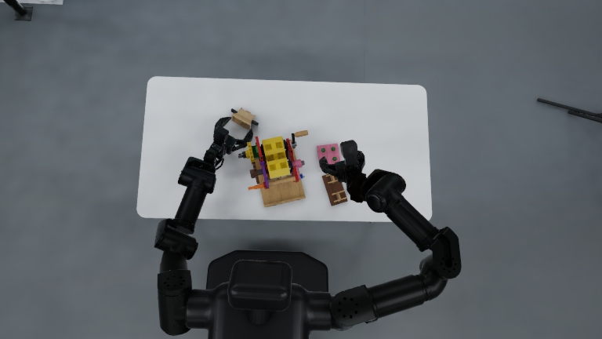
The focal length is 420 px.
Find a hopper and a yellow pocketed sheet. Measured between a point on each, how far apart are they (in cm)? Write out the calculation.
Hopper: at (241, 120), depth ≈ 170.3 cm
Yellow pocketed sheet: at (278, 164), depth ≈ 152.4 cm
Difference across the image ≈ 24.4 cm
Depth difference = 170.3 − 152.4 = 17.9 cm
Total distance = √(difference across the image² + depth difference²) = √(24.4² + 17.9²) = 30.3 cm
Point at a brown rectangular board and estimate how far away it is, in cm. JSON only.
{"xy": [332, 184], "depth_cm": 171.1}
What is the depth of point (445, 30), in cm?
276.4
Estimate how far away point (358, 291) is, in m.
1.082
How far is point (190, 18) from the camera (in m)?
2.691
